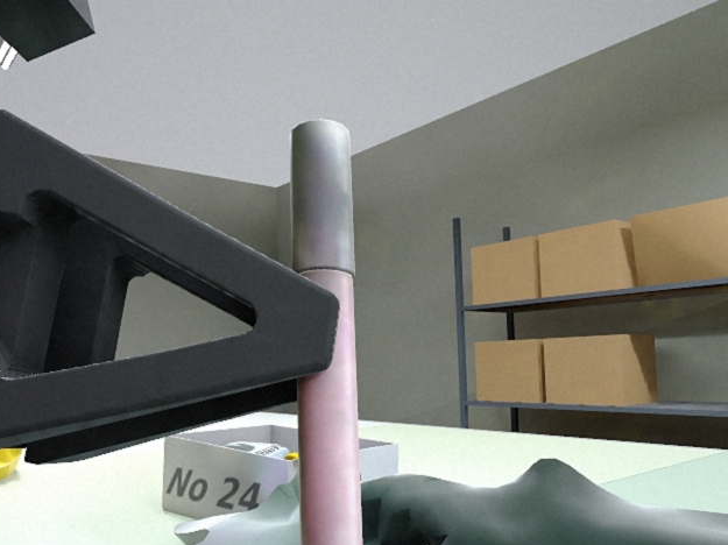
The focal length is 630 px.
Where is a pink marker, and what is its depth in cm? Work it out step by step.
Location: (318, 511)
Endpoints: (298, 451), (358, 449)
Size in the image = √((358 - 298)² + (451 - 449)²) = 60 px
Real size ≈ 1.2 cm
Depth = focal length · real size / size in the image = 630 · 1.2 / 60 = 12.6 cm
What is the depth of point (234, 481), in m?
1.007
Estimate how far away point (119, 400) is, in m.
0.116
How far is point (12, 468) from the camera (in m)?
1.603
